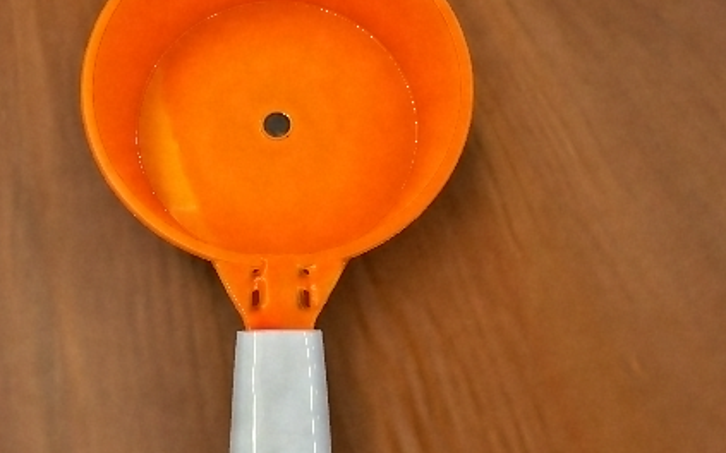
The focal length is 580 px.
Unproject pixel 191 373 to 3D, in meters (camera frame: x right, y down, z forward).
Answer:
(-0.043, 0.036, 0.134)

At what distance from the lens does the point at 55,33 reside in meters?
0.17

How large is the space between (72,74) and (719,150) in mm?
184

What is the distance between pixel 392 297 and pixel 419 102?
53mm

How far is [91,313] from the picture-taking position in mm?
137

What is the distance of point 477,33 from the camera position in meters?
0.19

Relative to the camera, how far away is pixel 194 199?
0.15m

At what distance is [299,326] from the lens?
4.57 inches

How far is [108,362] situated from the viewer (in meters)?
0.13

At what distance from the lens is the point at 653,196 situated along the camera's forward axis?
0.17 meters

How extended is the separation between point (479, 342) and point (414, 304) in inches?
0.70

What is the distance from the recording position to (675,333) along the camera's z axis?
0.15m

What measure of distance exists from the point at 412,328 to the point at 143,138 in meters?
0.09

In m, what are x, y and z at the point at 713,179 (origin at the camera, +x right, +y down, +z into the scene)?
(0.090, -0.011, 0.174)
